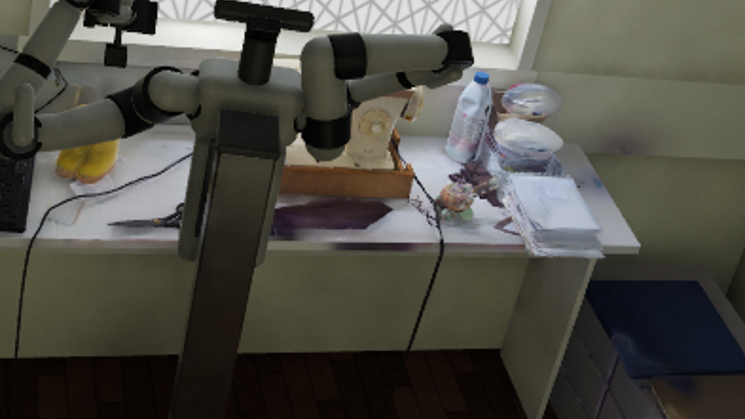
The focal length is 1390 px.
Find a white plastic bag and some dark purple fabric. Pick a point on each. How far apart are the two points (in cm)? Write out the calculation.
White plastic bag: at (533, 141), depth: about 342.5 cm
Dark purple fabric: at (355, 211), depth: about 318.4 cm
Gap across the image: about 43.6 cm
Depth gap = 342.5 - 318.4 = 24.1 cm
Distance = sqrt(gap across the image^2 + depth gap^2) = sqrt(43.6^2 + 24.1^2) = 49.8 cm
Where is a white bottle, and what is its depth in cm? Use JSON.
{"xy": [472, 99], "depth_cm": 343.4}
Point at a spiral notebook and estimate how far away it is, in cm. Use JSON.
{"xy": [556, 198], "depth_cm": 336.4}
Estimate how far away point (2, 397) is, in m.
3.426
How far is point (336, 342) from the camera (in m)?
3.873
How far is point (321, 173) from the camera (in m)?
3.199
